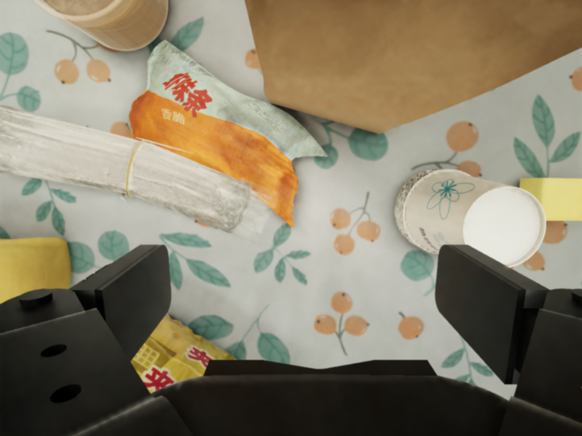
What's the spatial distance between pixel (x=269, y=309) and pixel (x=281, y=298)? Give it in inches. Leave out the unit.
Answer:
0.6
Say the depth of pixel (x=252, y=147). Give it in inches. Leave out the unit.
Answer:
11.1
how far pixel (x=515, y=175) from pixel (x=34, y=344)
Give it in inches. Leave out the unit.
Answer:
14.1
Let me know the depth of pixel (x=515, y=175). Give it in inches. Leave out the unit.
Answer:
12.0
